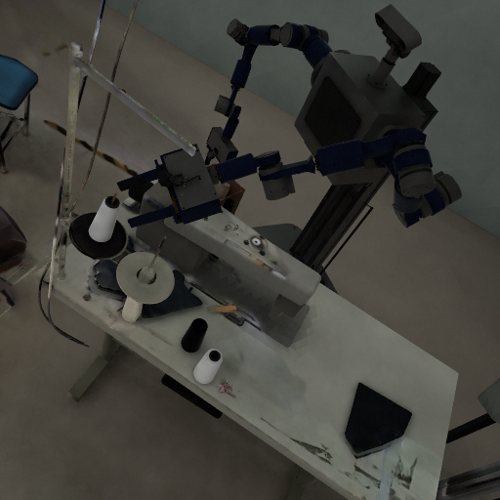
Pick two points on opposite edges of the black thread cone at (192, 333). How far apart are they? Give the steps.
Real span ≈ 5.0 cm
Opposite edges: (186, 330), (202, 340)
Span in the image = √((202 − 186)² + (340 − 330)²) = 19 px
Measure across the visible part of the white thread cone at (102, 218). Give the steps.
Real span ≈ 4.0 cm
Opposite edges: (95, 216), (115, 222)
Span in the image = √((115 − 95)² + (222 − 216)²) = 21 px
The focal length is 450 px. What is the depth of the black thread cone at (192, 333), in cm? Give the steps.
Depth = focal length × real span ÷ span in the image = 450 × 5.0 ÷ 19 = 118.4 cm
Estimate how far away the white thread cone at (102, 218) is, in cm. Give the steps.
Depth = focal length × real span ÷ span in the image = 450 × 4.0 ÷ 21 = 85.7 cm
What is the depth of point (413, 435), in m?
1.263
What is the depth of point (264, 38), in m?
1.562
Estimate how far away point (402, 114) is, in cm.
121.4
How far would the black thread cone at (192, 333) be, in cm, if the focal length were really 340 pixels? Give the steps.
Depth = focal length × real span ÷ span in the image = 340 × 5.0 ÷ 19 = 89.5 cm
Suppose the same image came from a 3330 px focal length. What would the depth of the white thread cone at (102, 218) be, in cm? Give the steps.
Depth = focal length × real span ÷ span in the image = 3330 × 4.0 ÷ 21 = 634.3 cm
